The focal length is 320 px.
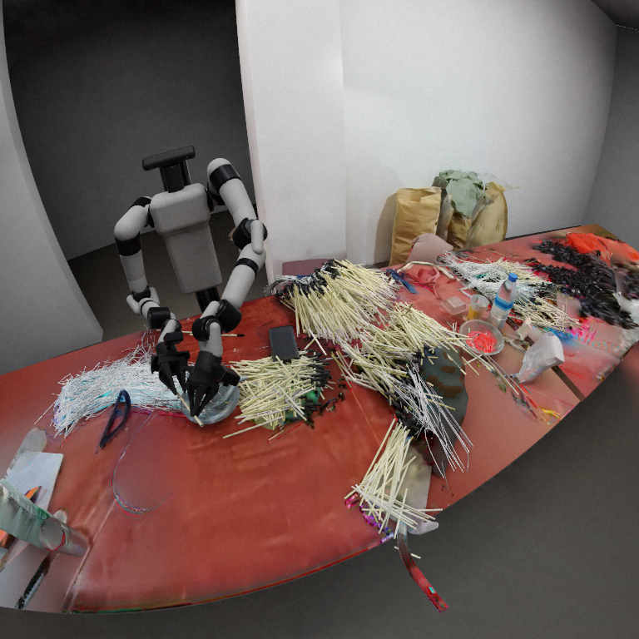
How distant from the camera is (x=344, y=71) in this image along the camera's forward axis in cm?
149.5

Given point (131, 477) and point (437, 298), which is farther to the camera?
point (437, 298)

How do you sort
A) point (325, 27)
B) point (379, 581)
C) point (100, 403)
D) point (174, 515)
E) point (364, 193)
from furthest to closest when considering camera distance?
point (364, 193) → point (325, 27) → point (379, 581) → point (100, 403) → point (174, 515)

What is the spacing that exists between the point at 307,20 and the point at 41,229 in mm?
1873

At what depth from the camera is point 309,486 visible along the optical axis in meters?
0.666

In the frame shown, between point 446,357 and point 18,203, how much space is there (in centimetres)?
227.1

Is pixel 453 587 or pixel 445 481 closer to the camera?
pixel 445 481

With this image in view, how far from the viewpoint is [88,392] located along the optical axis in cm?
83.5

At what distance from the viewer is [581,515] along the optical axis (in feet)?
3.108

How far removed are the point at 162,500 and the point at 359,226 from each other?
209.8cm

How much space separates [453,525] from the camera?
1066 mm

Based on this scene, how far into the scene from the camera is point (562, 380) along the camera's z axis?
85.5cm

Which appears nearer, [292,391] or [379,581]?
[292,391]

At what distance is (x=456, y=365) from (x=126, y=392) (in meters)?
0.963

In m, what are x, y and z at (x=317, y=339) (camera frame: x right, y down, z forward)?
(-0.007, 0.063, 1.026)

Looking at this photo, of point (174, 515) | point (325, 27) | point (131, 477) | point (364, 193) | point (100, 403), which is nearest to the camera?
point (174, 515)

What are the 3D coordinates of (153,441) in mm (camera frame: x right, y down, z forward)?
(-456, 335, 748)

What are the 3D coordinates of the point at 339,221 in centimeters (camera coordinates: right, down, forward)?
(12.0, -60.0, 188.5)

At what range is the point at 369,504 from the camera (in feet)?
2.018

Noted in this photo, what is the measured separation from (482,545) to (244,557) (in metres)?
1.051

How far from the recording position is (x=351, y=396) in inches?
33.62

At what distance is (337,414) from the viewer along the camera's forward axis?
812 mm

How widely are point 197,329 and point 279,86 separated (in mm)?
1293
